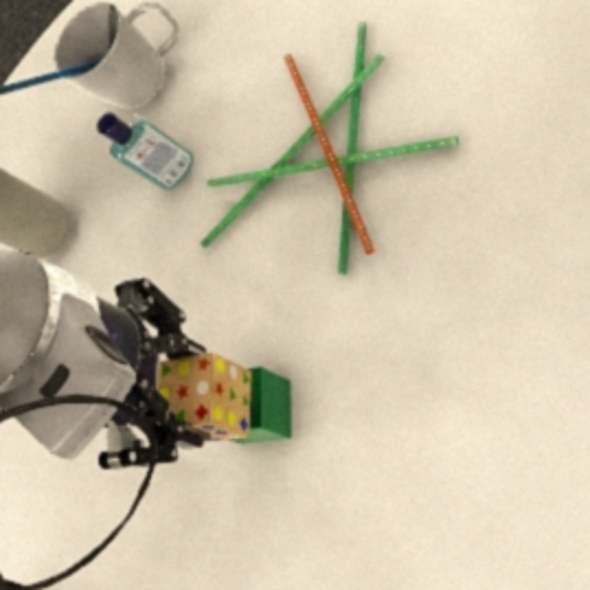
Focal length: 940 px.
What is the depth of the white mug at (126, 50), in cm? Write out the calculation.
Physical size: about 11.6 cm
Endpoints: (63, 28), (164, 64)
Size in pixels = sqrt((164 - 63)^2 + (64 - 28)^2) = 107 px
Distance from the camera = focal length * physical size / size in pixels = 940 * 11.6 / 107 = 101.9 cm
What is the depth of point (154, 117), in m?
1.030
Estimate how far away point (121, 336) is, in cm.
61.1
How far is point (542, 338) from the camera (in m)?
0.699
